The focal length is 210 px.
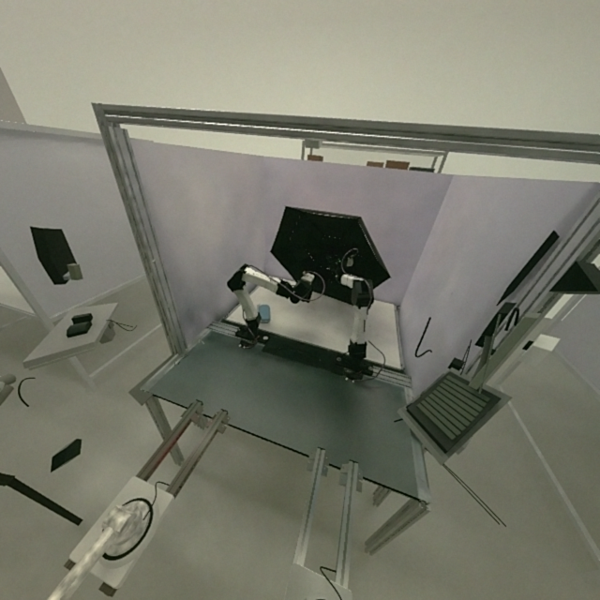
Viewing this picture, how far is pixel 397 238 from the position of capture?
4.957ft

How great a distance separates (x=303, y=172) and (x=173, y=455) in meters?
1.966

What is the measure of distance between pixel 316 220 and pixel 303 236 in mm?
182

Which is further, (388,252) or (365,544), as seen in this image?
(388,252)

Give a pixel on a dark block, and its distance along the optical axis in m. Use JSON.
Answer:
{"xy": [82, 328], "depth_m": 0.704}

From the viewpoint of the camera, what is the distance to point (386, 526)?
941 mm

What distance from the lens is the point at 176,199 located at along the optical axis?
0.925m

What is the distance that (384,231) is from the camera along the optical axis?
4.956ft

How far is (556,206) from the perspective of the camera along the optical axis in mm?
516

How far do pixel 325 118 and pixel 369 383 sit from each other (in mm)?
1063

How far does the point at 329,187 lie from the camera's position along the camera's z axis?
147.8 cm

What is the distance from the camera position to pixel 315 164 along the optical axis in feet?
4.712

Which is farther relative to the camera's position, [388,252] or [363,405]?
[388,252]

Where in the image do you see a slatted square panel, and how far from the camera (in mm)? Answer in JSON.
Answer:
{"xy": [446, 415], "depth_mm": 551}

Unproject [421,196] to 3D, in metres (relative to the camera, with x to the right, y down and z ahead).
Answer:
(0.766, -0.654, 1.349)

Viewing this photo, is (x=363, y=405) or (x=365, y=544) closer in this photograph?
(x=363, y=405)

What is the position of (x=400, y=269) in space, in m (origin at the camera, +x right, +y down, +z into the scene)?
(0.758, -0.229, 1.608)

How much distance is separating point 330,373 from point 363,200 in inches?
45.27

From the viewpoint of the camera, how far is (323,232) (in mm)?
1465
